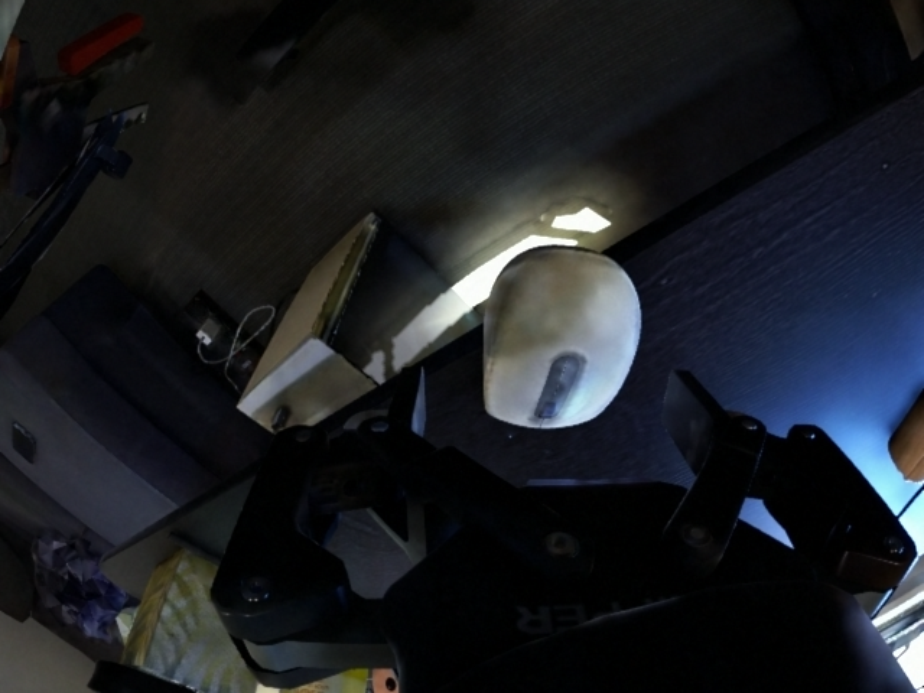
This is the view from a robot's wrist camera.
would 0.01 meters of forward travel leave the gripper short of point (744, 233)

Yep

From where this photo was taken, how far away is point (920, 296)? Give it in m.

0.178 meters

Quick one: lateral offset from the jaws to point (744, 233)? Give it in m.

Right: 0.088 meters

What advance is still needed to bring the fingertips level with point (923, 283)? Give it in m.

0.024 meters

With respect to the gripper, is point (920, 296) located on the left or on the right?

Right

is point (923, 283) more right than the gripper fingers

Yep

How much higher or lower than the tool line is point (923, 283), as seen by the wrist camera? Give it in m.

Up: 0.044 meters

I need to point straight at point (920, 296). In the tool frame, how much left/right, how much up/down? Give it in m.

Right: 0.236 meters, then up: 0.035 meters

